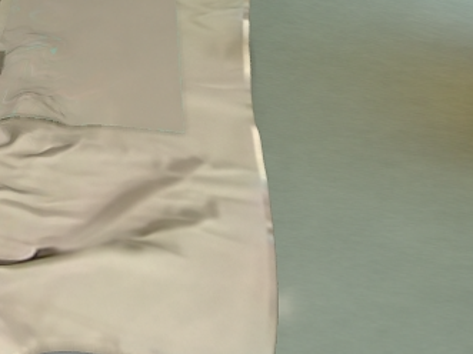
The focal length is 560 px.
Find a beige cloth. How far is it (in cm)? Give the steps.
Location: (95, 63)
Endpoints: (1, 34), (178, 45)
Size in the image = sqrt((178 - 1)^2 + (45 - 34)^2) = 177 px
True size: about 42.1 cm
Distance = focal length * true size / size in the image = 560 * 42.1 / 177 = 133.2 cm
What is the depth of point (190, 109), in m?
1.282
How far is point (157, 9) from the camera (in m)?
1.520
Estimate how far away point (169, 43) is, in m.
1.426
